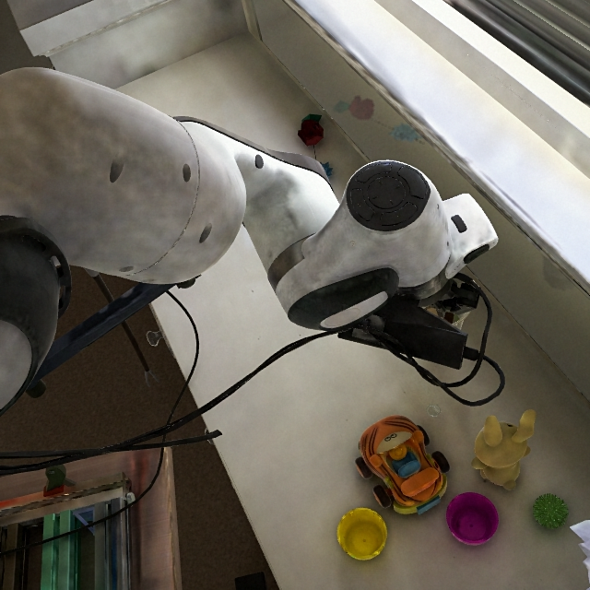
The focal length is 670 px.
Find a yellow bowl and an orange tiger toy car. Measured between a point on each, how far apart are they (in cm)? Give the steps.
Yellow bowl: at (364, 536), depth ≈ 82.5 cm
Orange tiger toy car: at (396, 451), depth ≈ 82.9 cm
Offset in the image plane ≈ 11.1 cm
Depth offset = 82.9 − 82.5 = 0.4 cm
Straight-line distance = √(offset in the image plane² + depth offset²) = √(11.1² + 0.4²) = 11.1 cm
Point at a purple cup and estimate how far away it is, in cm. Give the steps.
Position in the image: (468, 512)
Edges: (446, 518), (498, 518)
Span in pixels = 498 − 446 = 52 px
Actual span ≈ 6.2 cm
Depth = focal length × actual span ÷ span in pixels = 670 × 6.2 ÷ 52 = 79.9 cm
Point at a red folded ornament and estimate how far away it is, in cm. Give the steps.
Position in the image: (309, 131)
Edges: (302, 141), (318, 123)
Span in pixels = √((318 − 302)² + (141 − 123)²) = 24 px
Actual span ≈ 4.6 cm
Depth = focal length × actual span ÷ span in pixels = 670 × 4.6 ÷ 24 = 128.4 cm
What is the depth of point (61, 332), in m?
2.244
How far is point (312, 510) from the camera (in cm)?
85.9
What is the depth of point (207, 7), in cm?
146.6
